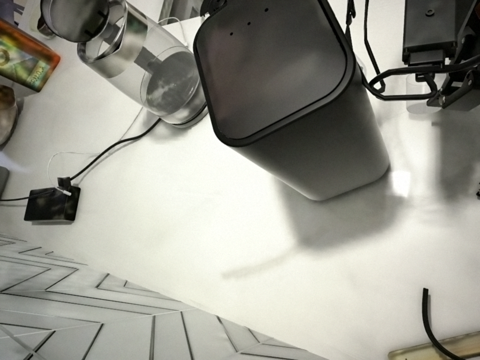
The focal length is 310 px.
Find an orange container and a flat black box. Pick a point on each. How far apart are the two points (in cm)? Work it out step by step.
Orange container: at (32, 61), depth ≈ 102.5 cm
Flat black box: at (52, 206), depth ≈ 80.4 cm
Offset in the image plane ≈ 50.4 cm
Depth offset = 102.5 - 80.4 = 22.1 cm
Straight-line distance = sqrt(offset in the image plane^2 + depth offset^2) = sqrt(50.4^2 + 22.1^2) = 55.0 cm
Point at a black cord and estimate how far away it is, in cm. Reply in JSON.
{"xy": [425, 297], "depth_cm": 36.4}
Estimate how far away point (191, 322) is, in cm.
46.2
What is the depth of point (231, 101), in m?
0.289
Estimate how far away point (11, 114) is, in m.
1.082
